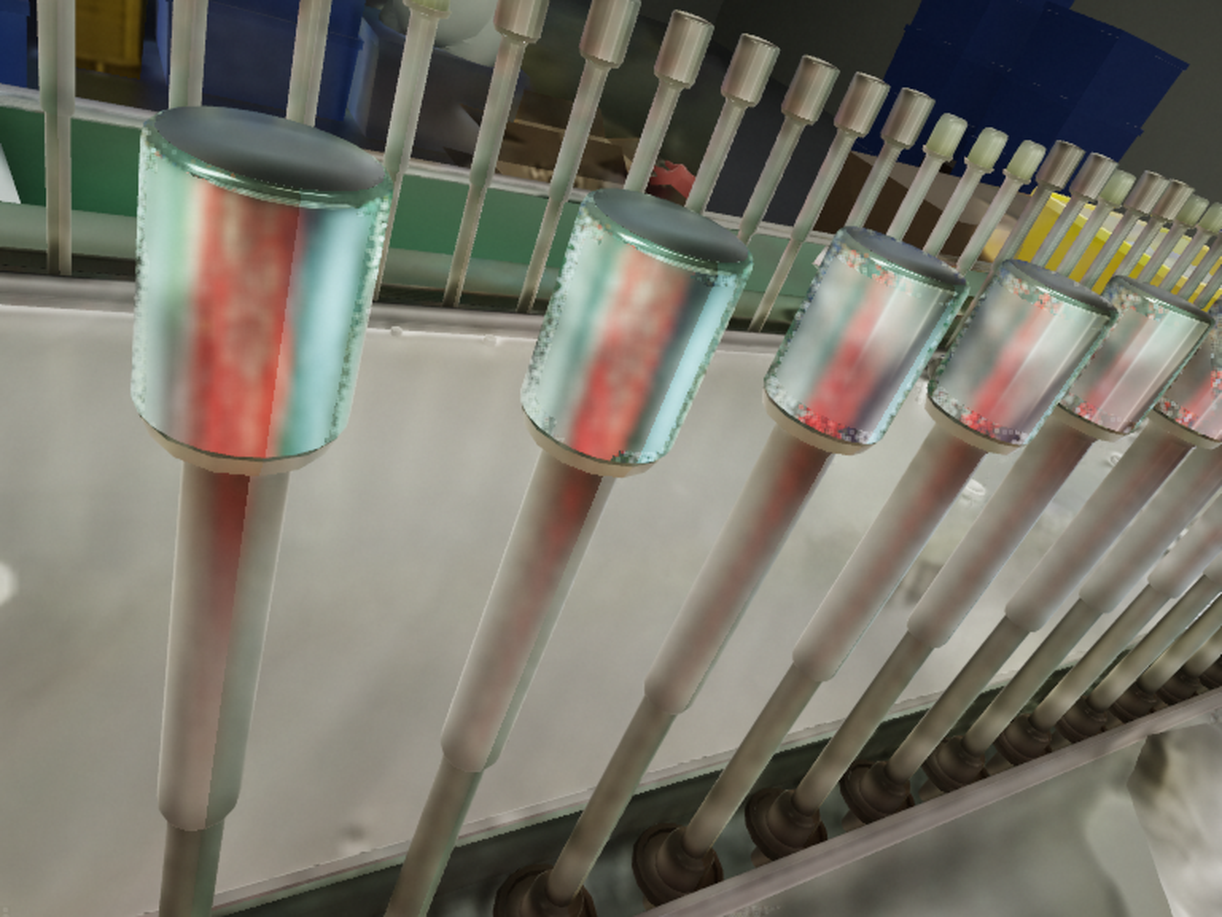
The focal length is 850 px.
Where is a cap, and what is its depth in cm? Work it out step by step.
Location: (867, 365)
Opposite edges: (819, 429), (911, 245)
Size in pixels = √((911 - 819)² + (429 - 245)²) = 206 px
Real size ≈ 3.6 cm
Depth = focal length × real size / size in pixels = 850 × 3.6 / 206 = 14.9 cm
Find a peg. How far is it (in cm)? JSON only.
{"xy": [204, 663], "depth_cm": 12.4}
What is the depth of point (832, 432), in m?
0.16
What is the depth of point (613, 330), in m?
0.11
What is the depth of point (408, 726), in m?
0.28
